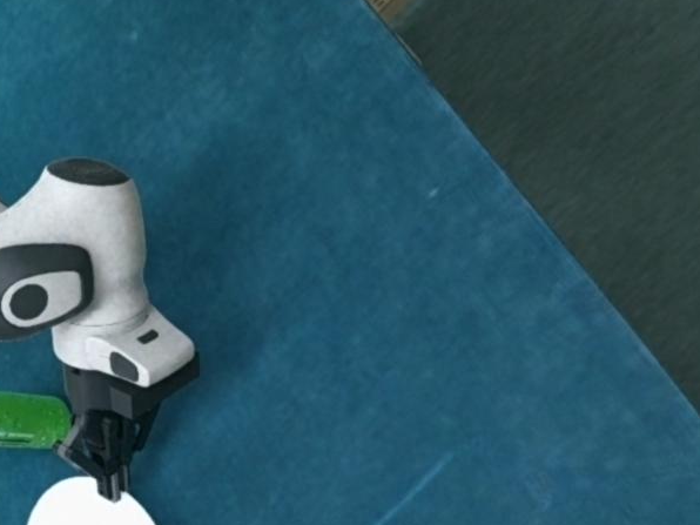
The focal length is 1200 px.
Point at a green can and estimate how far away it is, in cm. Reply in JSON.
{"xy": [49, 415], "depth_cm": 126.0}
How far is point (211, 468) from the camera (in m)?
1.20
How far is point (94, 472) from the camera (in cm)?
113.1
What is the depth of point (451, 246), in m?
1.09
